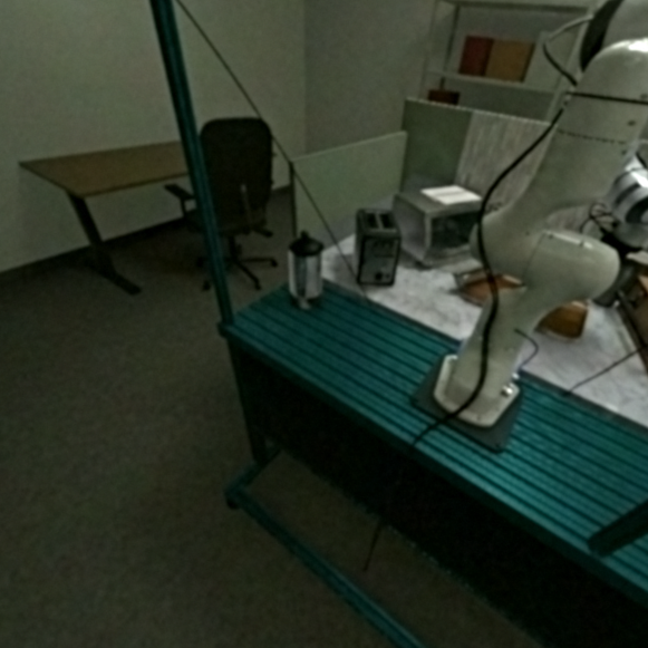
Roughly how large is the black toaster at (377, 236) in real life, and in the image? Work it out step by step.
Actual size ≈ 27.1 cm
Opposite edges: (374, 285), (380, 209)
Size in the image = √((380 - 374)² + (285 - 209)²) = 76 px
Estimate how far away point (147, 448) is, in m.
1.518
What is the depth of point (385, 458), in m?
0.790
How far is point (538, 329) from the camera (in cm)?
101.3
